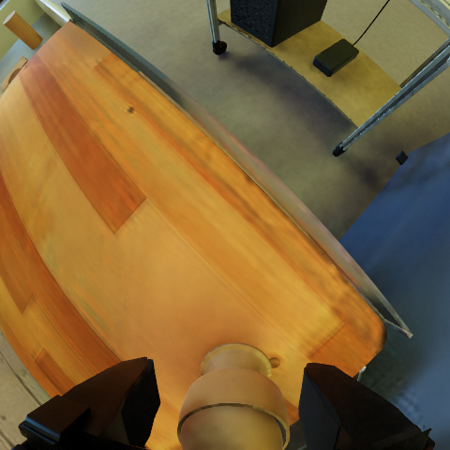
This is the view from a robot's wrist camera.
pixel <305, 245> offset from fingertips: right: 40 mm; up: 55 mm; forward: 49 mm
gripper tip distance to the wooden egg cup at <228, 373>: 16 mm
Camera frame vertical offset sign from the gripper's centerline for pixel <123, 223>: up
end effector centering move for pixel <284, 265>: right: 28 mm; up: 44 mm
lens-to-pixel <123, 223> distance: 128 mm
